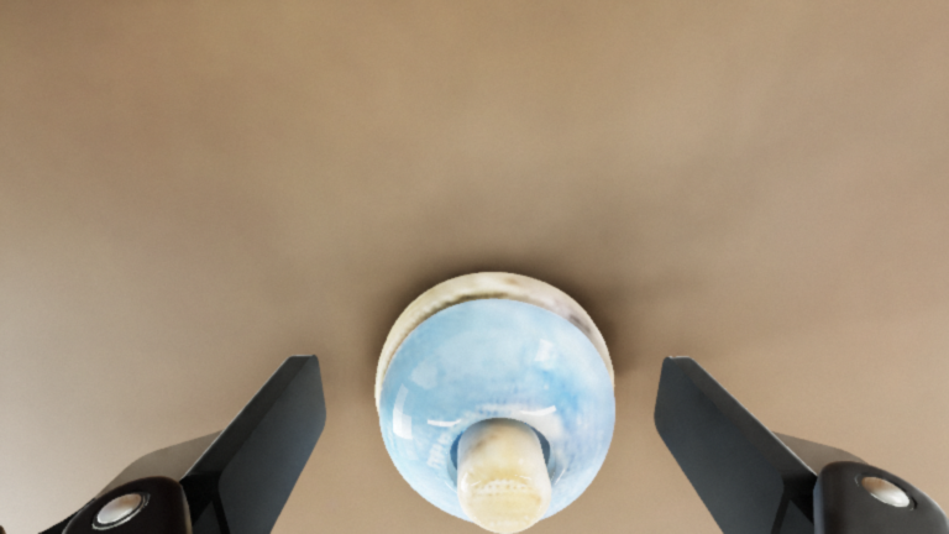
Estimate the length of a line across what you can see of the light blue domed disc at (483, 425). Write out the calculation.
Physical span ≈ 5.8 cm
Edges: (447, 511), (545, 283)
Span in the image = √((545 - 447)² + (511 - 283)²) = 248 px
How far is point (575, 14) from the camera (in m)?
0.09
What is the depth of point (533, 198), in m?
0.10
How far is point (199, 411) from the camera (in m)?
0.12
